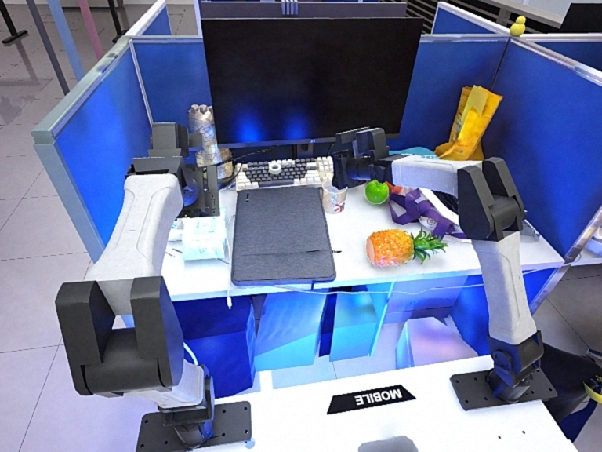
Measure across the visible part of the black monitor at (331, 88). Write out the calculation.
Physical size ≈ 60.6 cm
Endpoints: (210, 89), (409, 88)
Apparent size = sqrt((409 - 210)^2 + (89 - 88)^2) = 199 px
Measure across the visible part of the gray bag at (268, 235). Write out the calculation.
Physical size ≈ 28.1 cm
Endpoints: (233, 234), (329, 239)
Apparent size = sqrt((329 - 233)^2 + (239 - 234)^2) = 96 px
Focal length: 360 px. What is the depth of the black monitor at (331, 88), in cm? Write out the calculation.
Depth = focal length * physical size / apparent size = 360 * 60.6 / 199 = 109.6 cm
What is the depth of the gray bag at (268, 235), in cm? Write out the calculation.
Depth = focal length * physical size / apparent size = 360 * 28.1 / 96 = 105.4 cm
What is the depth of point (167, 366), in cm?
34.3
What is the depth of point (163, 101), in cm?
117.5
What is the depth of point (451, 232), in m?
1.067
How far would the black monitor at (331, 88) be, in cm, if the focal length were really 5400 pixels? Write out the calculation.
Depth = focal length * physical size / apparent size = 5400 * 60.6 / 199 = 1644.4 cm
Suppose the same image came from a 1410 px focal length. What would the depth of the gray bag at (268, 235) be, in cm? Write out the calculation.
Depth = focal length * physical size / apparent size = 1410 * 28.1 / 96 = 412.7 cm
